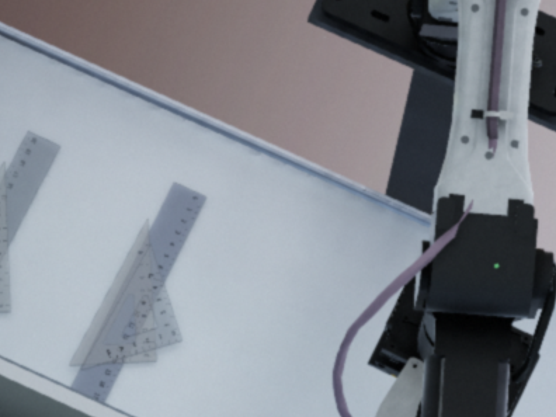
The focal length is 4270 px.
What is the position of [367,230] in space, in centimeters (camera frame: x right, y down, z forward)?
(6.6, 1.7, 318.6)

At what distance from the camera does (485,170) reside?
2.746 m

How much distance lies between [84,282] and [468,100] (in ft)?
1.656

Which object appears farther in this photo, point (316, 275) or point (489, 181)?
point (316, 275)

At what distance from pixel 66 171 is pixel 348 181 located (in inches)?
8.32

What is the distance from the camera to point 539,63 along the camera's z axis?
3173 mm

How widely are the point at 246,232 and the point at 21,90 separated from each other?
0.660ft

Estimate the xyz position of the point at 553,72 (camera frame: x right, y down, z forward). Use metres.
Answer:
(0.207, -0.102, 3.202)

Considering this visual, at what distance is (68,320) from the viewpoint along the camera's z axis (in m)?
3.152

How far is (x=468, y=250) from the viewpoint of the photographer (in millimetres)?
2742

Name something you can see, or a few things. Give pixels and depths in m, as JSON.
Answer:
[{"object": "stacked long set square", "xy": [134, 257], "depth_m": 3.166}, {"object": "small set square", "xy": [122, 315], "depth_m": 3.149}, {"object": "clear ruler", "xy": [28, 173], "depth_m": 3.184}]

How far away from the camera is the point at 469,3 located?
2.756 meters

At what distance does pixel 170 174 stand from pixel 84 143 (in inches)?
2.69

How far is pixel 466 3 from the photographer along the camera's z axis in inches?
108.55

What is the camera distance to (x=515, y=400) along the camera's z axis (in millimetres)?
2943

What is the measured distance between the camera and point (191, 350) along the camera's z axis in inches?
124.00
